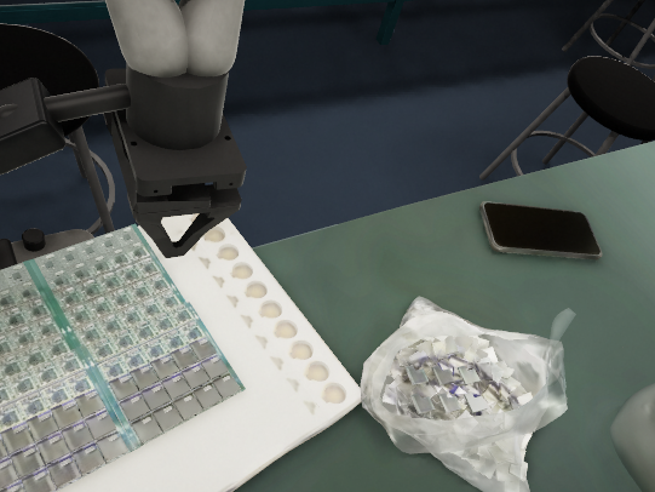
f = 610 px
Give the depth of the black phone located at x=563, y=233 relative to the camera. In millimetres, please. 814 mm.
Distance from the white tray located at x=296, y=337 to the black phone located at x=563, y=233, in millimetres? 417 mm.
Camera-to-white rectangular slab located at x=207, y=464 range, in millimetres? 521 mm.
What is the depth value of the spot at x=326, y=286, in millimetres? 681 mm.
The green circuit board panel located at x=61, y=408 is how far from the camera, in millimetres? 516 mm.
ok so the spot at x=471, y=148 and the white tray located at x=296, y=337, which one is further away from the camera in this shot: The spot at x=471, y=148.
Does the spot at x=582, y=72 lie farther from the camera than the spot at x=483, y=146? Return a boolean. False
